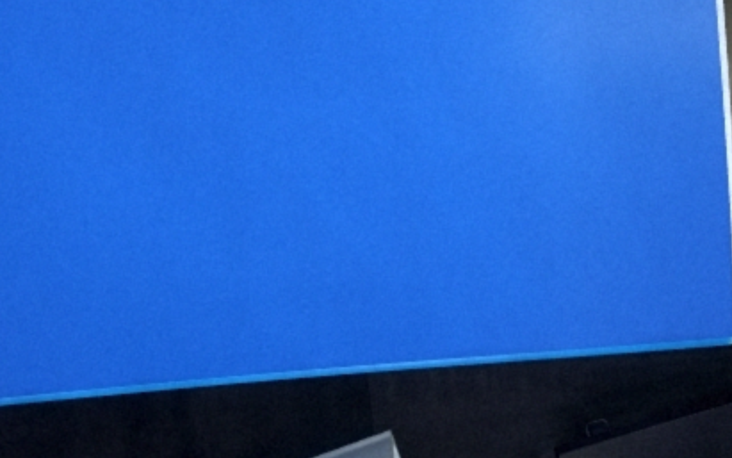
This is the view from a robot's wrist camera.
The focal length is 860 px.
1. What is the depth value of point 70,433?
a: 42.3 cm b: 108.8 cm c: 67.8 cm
b
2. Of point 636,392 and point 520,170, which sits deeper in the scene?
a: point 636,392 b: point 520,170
a
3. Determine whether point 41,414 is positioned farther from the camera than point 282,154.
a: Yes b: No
a
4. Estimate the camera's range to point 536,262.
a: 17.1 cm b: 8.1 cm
b
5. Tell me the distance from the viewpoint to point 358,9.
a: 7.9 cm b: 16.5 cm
a
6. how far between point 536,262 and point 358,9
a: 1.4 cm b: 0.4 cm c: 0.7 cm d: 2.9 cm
d
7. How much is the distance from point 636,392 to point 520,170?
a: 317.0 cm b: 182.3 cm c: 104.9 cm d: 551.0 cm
c
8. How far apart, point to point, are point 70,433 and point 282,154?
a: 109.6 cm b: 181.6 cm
a
